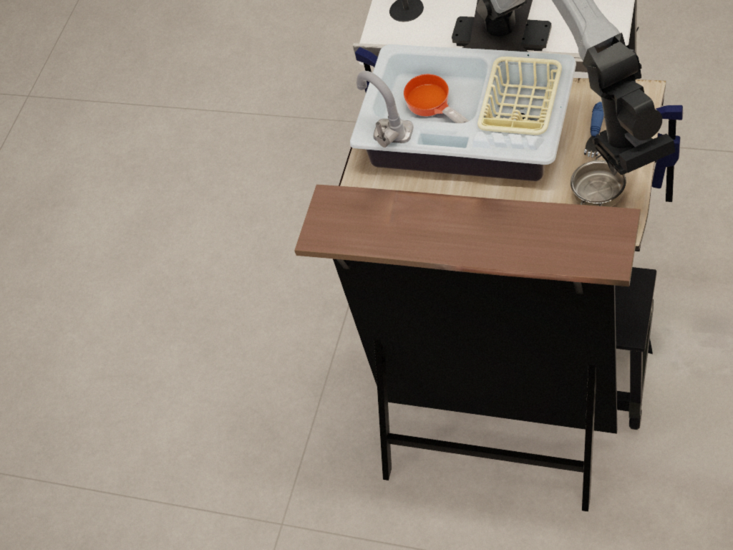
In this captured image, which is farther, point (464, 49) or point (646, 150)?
point (464, 49)

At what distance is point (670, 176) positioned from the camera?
2453 mm

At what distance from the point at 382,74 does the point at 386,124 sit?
0.463 feet

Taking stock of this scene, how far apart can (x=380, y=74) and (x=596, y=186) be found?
48.6 centimetres

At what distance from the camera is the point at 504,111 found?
2370mm

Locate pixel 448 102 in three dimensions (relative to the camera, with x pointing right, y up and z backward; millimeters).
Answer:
(163, 343, -2417)

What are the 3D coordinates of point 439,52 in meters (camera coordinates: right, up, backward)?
(0.146, 0.442, -2.415)

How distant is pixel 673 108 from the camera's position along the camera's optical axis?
2.289 meters

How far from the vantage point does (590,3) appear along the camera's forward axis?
6.697 feet

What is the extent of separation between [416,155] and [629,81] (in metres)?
0.447

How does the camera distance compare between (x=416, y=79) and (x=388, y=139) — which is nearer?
(x=388, y=139)

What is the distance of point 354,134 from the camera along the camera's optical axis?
7.653ft

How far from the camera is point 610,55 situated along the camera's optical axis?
201.7cm

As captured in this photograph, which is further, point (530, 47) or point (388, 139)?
point (530, 47)

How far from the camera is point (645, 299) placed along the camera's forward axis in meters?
2.551

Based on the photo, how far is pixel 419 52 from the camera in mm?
2425

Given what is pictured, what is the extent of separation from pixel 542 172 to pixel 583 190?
8.3cm
